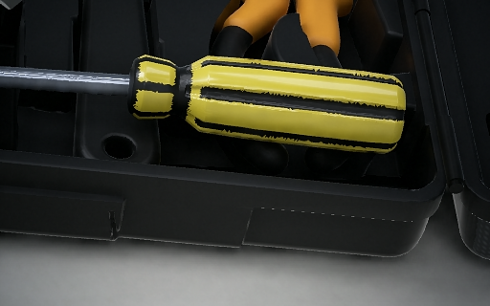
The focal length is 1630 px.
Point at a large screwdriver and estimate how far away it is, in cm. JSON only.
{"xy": [254, 100], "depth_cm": 47.0}
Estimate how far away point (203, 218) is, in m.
0.47
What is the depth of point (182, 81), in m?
0.47
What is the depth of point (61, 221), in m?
0.46
